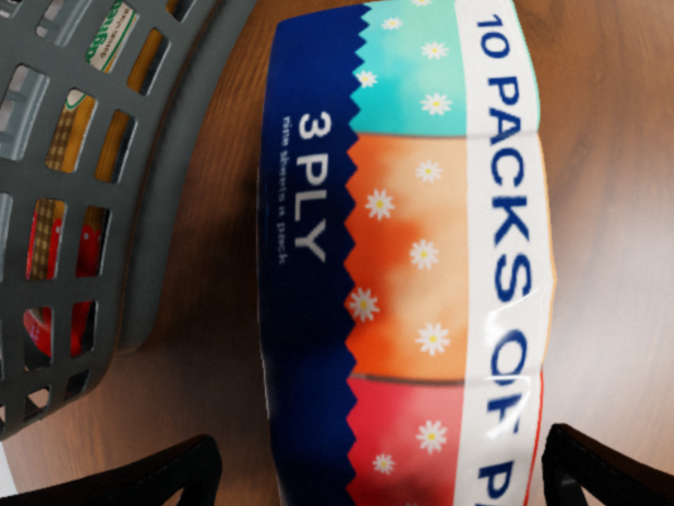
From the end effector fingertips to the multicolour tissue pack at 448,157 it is 3 in.
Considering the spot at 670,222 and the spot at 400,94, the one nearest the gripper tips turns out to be the spot at 400,94.
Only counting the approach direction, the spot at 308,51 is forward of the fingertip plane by 1 in.
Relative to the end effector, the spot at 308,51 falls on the left.
